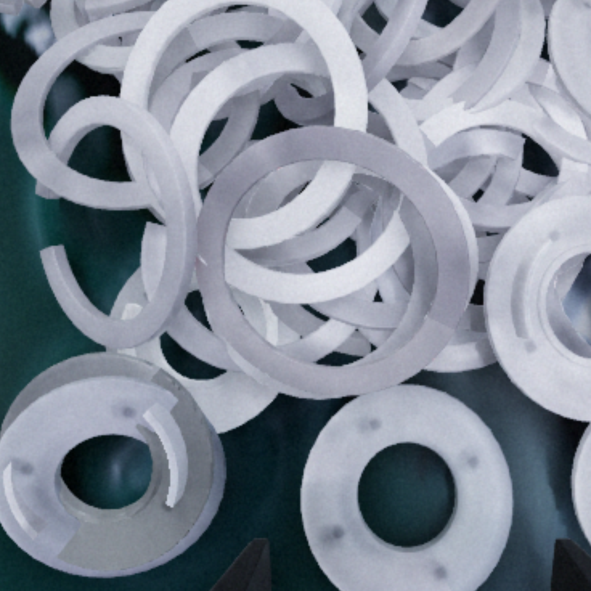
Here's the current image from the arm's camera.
Depth reading at the ring seen at (248, 338)?
Options: 6.0 cm | 18.1 cm | 10.4 cm
10.4 cm
how far away is the surface at (244, 277) from the ring seen at (248, 338)
Use centimeters.
1.2 cm
Depth to the disc seen at (333, 471), please.
Options: 11.9 cm | 19.4 cm
11.9 cm
Estimate the distance between the camera and the surface at (193, 362).
Options: 23.1 cm | 13.3 cm
13.3 cm
nearer the camera? the surface at (26, 206) or the surface at (537, 532)
Options: the surface at (26, 206) | the surface at (537, 532)
the surface at (537, 532)
Using depth, how far is the disc seen at (333, 471) from the surface at (26, 206)?
Options: 22.1 cm | 48.2 cm | 105.5 cm | 10.1 cm
10.1 cm
Give the depth of the surface at (130, 556) relative to the camera.
Options: 99.2 cm | 12.4 cm | 24.8 cm | 49.6 cm
12.4 cm
What distance separates the surface at (130, 556) from the surface at (188, 466)?
Options: 2.3 cm | 9.9 cm | 20.4 cm | 4.8 cm
2.3 cm
